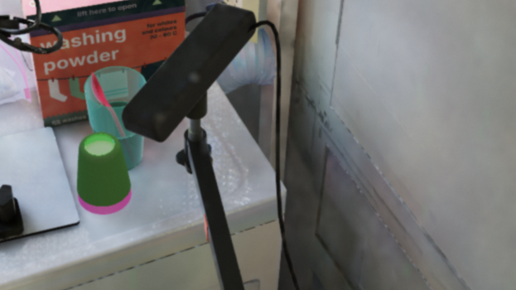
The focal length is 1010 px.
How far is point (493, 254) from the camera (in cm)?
127.5
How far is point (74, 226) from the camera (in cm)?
140.4
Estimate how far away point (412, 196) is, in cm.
143.4
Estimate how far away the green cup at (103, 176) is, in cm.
141.9
